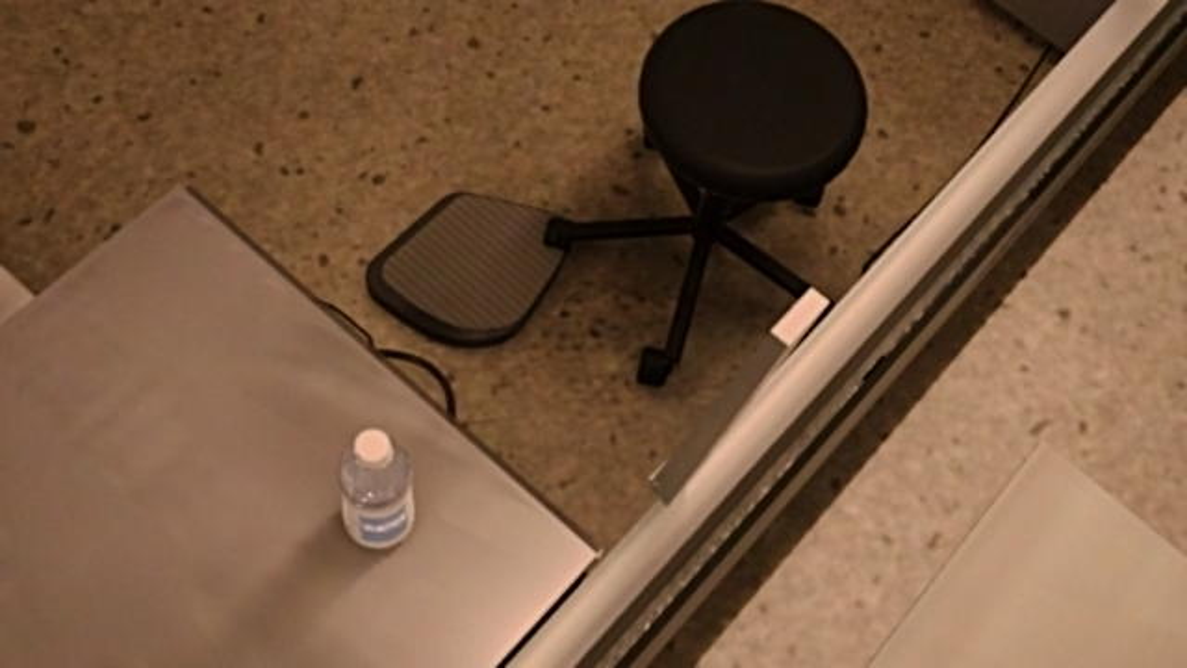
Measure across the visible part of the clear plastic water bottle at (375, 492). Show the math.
Physical size ≈ 6.1 cm
Endpoints: (341, 494), (411, 491)
Size in the image = √((411 - 341)² + (494 - 491)²) = 70 px
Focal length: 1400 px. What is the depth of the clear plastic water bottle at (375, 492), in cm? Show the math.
Distance from the camera = focal length · physical size / size in the image = 1400 · 6.1 / 70 = 122.0 cm
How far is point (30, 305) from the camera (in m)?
1.424
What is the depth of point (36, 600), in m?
1.297
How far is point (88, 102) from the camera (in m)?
2.487
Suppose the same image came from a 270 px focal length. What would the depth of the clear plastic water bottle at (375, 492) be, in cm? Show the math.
Distance from the camera = focal length · physical size / size in the image = 270 · 6.1 / 70 = 23.5 cm
